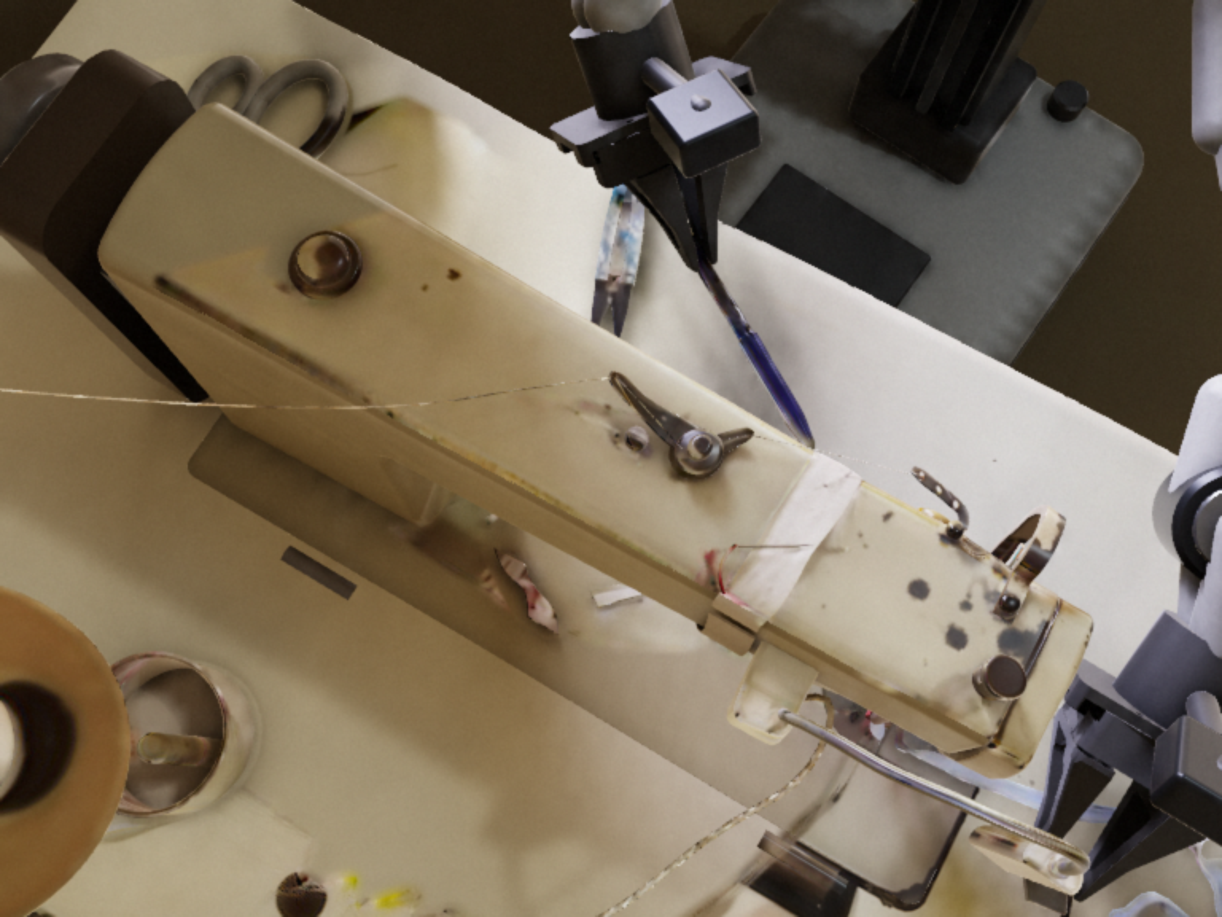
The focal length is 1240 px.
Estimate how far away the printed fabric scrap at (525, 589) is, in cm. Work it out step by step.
True span ≈ 5.5 cm
Endpoints: (500, 550), (554, 633)
Apparent span = √((554 − 500)² + (633 − 550)²) = 99 px
Depth = focal length × true span / apparent span = 1240 × 5.5 / 99 = 68.9 cm
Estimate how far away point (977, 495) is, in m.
0.716
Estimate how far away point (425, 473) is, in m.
0.560
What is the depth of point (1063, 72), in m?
1.681
